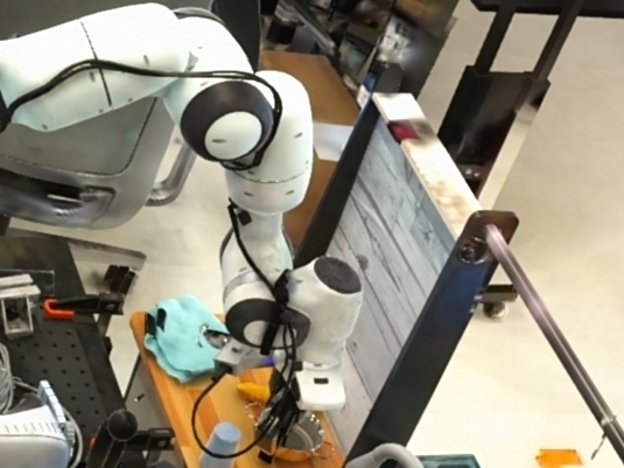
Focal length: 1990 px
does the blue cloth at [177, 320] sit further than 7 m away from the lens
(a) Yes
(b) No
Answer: b
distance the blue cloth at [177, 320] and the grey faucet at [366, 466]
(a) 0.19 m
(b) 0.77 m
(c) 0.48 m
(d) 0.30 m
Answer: c
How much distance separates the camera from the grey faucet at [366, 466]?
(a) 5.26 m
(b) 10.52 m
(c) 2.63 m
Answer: c
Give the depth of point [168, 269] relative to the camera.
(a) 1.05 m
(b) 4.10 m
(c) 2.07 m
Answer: b
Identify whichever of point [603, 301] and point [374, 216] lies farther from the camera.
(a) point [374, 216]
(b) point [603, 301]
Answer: b
